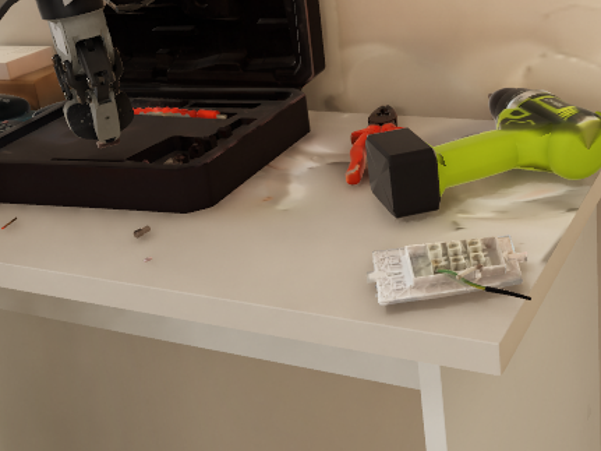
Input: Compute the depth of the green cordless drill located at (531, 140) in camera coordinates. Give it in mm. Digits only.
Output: 887
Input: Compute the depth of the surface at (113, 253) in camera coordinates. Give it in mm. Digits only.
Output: 892
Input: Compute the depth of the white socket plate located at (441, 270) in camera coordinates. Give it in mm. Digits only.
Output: 731
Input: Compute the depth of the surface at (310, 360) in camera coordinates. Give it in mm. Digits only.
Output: 1302
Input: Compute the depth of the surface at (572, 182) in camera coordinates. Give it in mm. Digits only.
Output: 905
